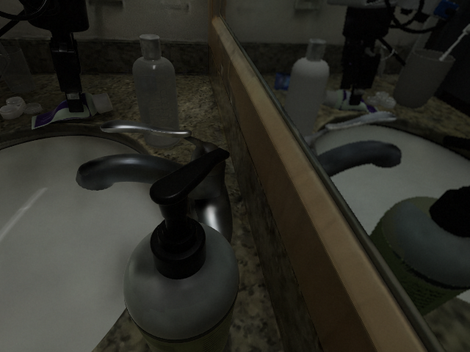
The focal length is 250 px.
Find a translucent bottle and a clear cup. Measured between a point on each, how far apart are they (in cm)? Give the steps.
Translucent bottle: at (156, 70), depth ≈ 33.5 cm
Clear cup: at (12, 64), depth ≈ 47.9 cm
Gap across the image ≈ 32.8 cm
Depth gap = 47.9 − 33.5 = 14.4 cm
Straight-line distance = √(gap across the image² + depth gap²) = √(32.8² + 14.4²) = 35.8 cm
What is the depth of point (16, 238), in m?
0.420
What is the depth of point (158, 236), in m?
0.117
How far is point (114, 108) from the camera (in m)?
0.499
